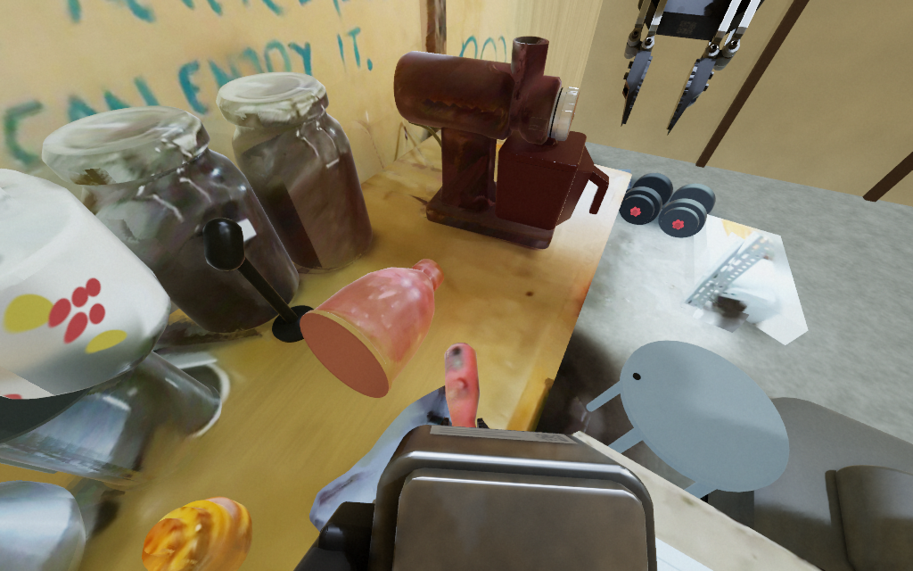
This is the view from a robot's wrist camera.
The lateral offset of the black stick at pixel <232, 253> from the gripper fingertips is 0.190 meters left.
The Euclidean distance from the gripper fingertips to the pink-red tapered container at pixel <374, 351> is 0.095 meters.
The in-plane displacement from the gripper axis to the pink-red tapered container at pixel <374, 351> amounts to 0.070 meters left and 0.027 meters up.
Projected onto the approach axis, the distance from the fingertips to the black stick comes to 0.078 meters.
